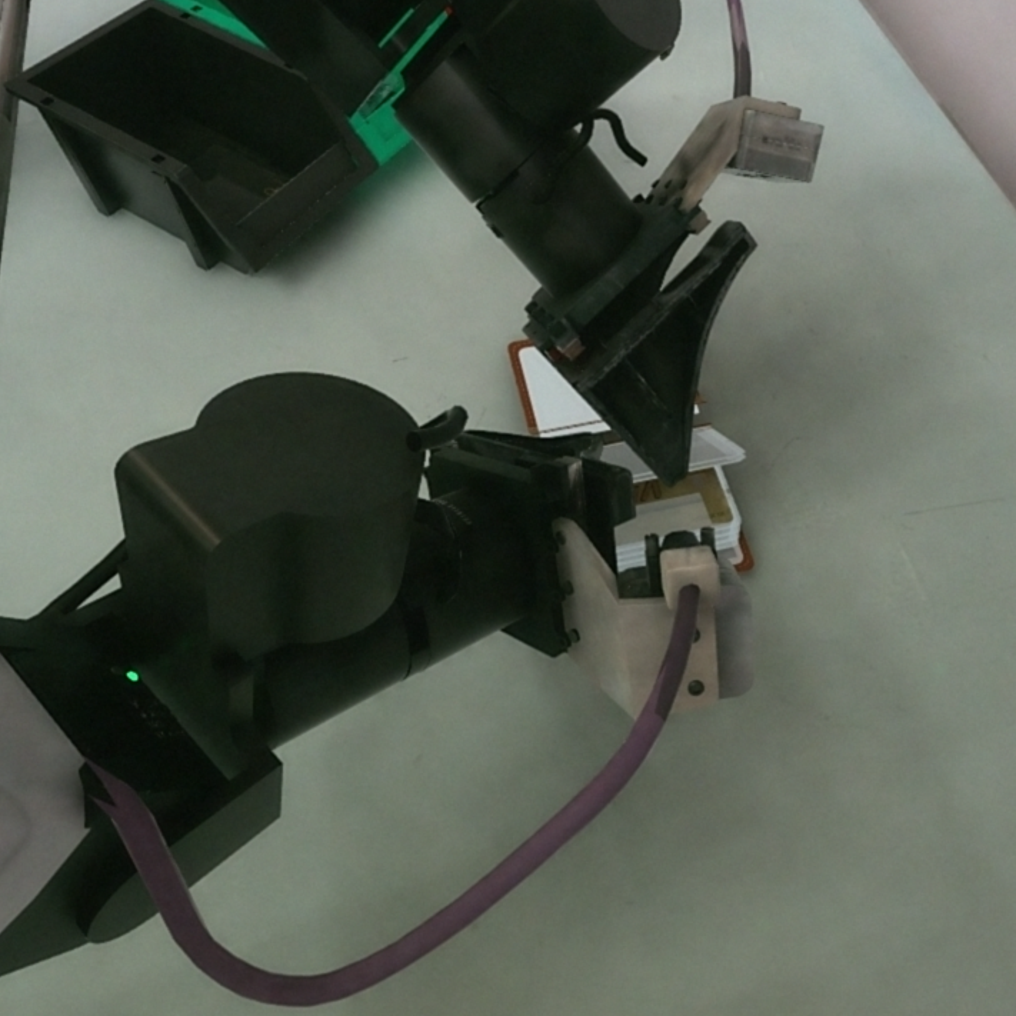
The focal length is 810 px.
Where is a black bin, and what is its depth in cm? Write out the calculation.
Pixel: (130, 86)
Edge pixels: (102, 24), (289, 243)
Apparent span = sqrt((289 - 102)**2 + (243 - 24)**2) = 288 px
True span ~ 19.2 cm
Depth = focal length * true span / apparent span = 810 * 19.2 / 288 = 54.0 cm
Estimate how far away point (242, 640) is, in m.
0.21
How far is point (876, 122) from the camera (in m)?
0.66
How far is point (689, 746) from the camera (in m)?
0.40
